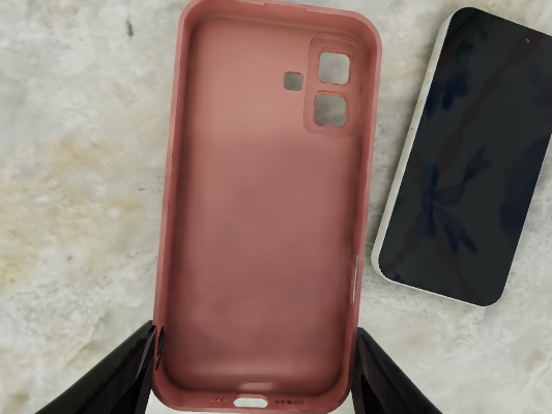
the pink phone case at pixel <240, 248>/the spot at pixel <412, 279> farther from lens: The spot at pixel <412, 279>
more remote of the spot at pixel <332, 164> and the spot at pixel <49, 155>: The spot at pixel <49, 155>
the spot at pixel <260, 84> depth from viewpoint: 10 cm
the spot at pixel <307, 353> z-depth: 10 cm
